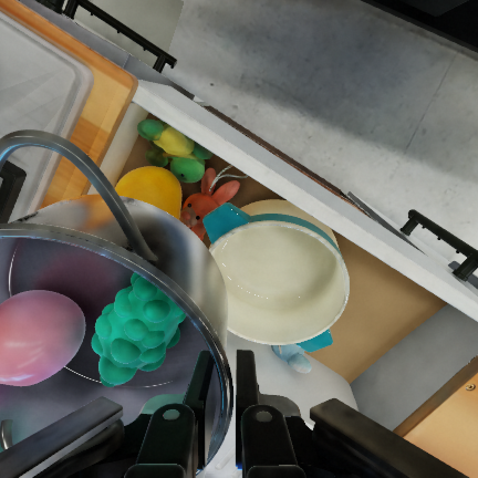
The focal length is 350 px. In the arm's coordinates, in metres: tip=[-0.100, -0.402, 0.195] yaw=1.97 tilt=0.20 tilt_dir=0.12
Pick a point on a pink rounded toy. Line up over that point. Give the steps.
Pink rounded toy: pixel (30, 343)
Where the gripper would land: (239, 219)
Gap right in the picture ~ -0.080 m
Gap up in the picture ~ 0.007 m, ignoring height (the point only appears below the landing spot because of the viewpoint)
Picture right, in the arm's axes = (cos(yaw), sin(yaw)) = (cos(1.97), sin(1.97)) = (-0.389, 0.921)
Picture up, in the arm's axes = (-sin(yaw), cos(yaw)) = (-0.921, -0.389)
Move = gap right * picture right + gap up * picture up = -0.080 * (-0.389, 0.921) + 0.007 * (-0.921, -0.389) = (0.025, -0.076) m
Target = tip + move = (-0.100, -0.402) + (0.025, -0.076) = (-0.075, -0.478) m
Length of the move = sqrt(0.025**2 + (-0.076)**2) = 0.080 m
Lined up before the move (within 0.02 m)? 0.080 >= 0.02, so no
